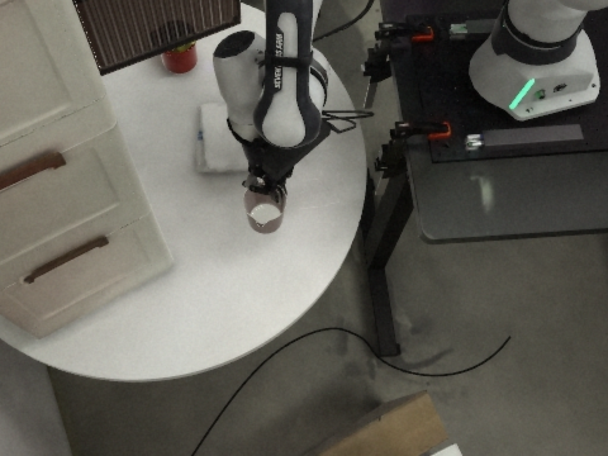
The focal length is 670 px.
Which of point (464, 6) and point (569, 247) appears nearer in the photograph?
point (464, 6)

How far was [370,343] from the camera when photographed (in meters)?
2.021

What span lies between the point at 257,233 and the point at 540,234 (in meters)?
0.533

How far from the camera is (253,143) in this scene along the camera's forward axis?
1098mm

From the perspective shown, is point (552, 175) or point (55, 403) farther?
point (55, 403)

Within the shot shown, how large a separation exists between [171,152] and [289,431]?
935 mm

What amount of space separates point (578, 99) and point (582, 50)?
9.3 centimetres

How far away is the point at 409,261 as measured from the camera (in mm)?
2127

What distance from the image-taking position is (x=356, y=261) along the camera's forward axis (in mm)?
2119

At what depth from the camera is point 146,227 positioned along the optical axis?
1092 mm

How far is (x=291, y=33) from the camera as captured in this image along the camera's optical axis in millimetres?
872

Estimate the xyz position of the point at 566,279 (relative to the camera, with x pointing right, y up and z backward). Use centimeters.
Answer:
(82.8, -16.2, -212.9)

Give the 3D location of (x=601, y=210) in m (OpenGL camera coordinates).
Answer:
(0.497, 0.029, -1.131)

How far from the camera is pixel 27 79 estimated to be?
666 millimetres

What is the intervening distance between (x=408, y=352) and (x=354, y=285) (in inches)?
10.30

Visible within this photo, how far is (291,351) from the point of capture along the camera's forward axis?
200.1 centimetres

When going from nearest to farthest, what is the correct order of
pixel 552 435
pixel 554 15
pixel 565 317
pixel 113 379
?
pixel 554 15 → pixel 113 379 → pixel 552 435 → pixel 565 317
